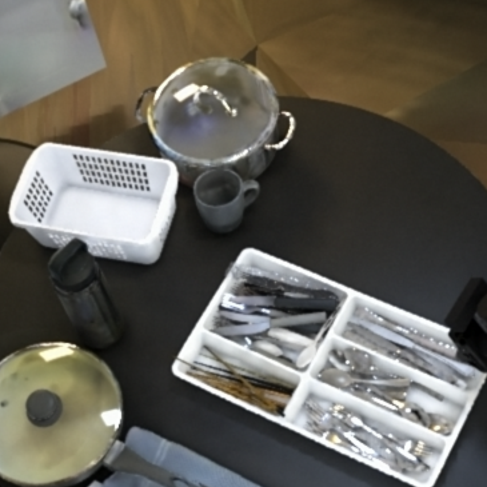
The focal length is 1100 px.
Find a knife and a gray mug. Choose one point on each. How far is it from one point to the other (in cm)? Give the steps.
Knife: pixel (367, 332), depth ≈ 198.0 cm
Gray mug: pixel (226, 214), depth ≈ 205.0 cm
Offset across the image ≈ 33.7 cm
Depth offset = 205.0 - 198.0 = 7.0 cm
Total distance = sqrt(offset across the image^2 + depth offset^2) = sqrt(33.7^2 + 7.0^2) = 34.4 cm
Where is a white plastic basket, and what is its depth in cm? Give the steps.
Pixel: (135, 220)
Opposite edges: (15, 190), (173, 214)
Size in the image = sqrt((173 - 15)^2 + (214 - 190)^2) = 160 px
Physical size ≈ 30.4 cm
Distance from the camera = focal length * physical size / size in the image = 1100 * 30.4 / 160 = 209.0 cm
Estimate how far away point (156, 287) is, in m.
2.090
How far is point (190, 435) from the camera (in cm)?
194.5
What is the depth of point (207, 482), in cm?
188.7
